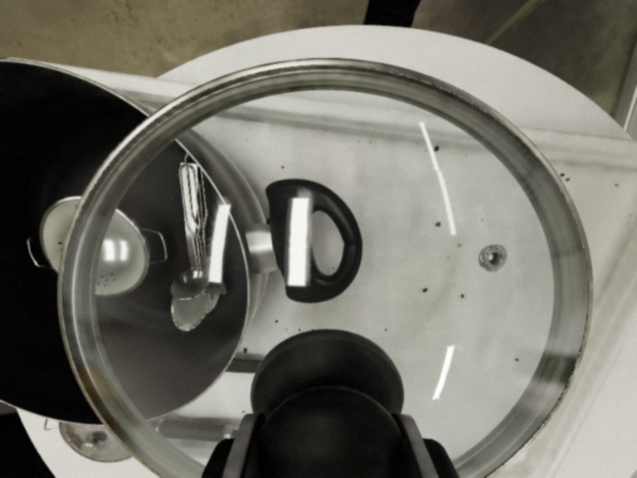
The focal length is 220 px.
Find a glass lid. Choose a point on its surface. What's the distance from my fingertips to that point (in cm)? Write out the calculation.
Where the fingertips would meet: at (326, 427), depth ≈ 7.9 cm
Glass lid: at (397, 271), depth ≈ 7.7 cm
Forward = object depth - fingertip depth = 7.7 - 7.9 = -0.2 cm
Right of the fingertips ≈ 2.4 cm
Down from the fingertips ≈ -5.6 cm
Total distance = √(forward² + right² + down²) = √((-0.2)² + 2.4² + (-5.6)²) = 6.1 cm
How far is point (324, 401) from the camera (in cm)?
6.3
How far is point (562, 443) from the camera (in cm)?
28.7
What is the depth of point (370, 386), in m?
0.077
